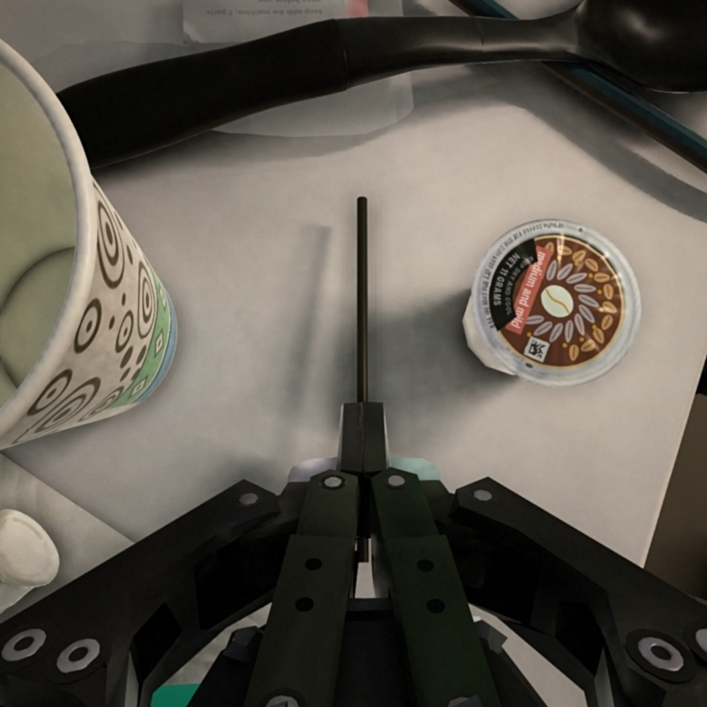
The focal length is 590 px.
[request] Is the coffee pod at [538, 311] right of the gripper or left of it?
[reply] Right
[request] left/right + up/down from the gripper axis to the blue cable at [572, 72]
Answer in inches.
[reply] Right: 3.0 in, up: 3.9 in
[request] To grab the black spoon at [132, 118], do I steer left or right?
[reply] Left
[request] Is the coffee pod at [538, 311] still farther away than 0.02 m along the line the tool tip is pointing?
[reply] No
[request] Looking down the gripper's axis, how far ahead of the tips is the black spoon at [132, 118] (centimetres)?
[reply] 5.8 cm
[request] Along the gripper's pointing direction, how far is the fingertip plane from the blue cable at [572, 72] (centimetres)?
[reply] 8.3 cm
